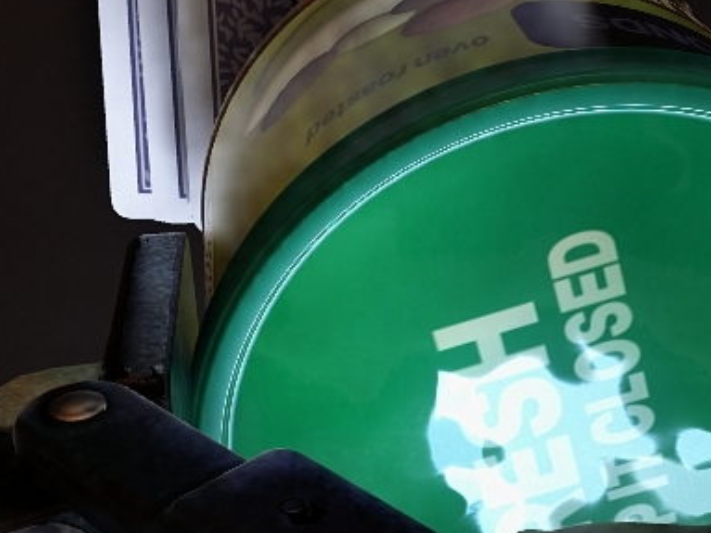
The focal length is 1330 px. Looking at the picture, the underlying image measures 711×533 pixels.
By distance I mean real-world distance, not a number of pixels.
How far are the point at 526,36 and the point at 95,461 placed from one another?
0.226 ft

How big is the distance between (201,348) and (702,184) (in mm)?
55

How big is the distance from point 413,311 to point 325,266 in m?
0.011

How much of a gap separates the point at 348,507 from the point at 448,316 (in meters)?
0.050

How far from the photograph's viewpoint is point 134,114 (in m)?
0.222

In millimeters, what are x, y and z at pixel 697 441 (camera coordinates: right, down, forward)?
(38, 20, 152)

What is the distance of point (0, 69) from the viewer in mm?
224

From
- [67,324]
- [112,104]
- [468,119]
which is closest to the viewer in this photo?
[468,119]

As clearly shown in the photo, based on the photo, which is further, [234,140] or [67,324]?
[67,324]

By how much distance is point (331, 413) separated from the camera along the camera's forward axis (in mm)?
145

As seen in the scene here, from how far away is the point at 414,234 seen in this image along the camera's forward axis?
136 mm

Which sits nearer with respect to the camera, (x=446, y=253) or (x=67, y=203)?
(x=446, y=253)

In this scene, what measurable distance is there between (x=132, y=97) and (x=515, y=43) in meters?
0.094

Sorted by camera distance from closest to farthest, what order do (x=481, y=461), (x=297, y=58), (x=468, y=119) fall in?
(x=468, y=119)
(x=481, y=461)
(x=297, y=58)

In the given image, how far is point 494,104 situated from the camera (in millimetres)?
129

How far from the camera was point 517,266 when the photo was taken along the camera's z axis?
0.139 meters

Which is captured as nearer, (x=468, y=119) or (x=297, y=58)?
(x=468, y=119)

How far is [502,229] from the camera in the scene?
13.7 cm

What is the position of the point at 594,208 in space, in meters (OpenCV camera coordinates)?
(0.024, -0.006, 0.137)

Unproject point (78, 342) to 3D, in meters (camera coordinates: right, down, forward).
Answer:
(-0.051, 0.014, 0.246)

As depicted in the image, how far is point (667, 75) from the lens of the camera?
0.427 ft

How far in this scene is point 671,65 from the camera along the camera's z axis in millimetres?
131

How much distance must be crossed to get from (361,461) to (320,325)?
0.018 metres
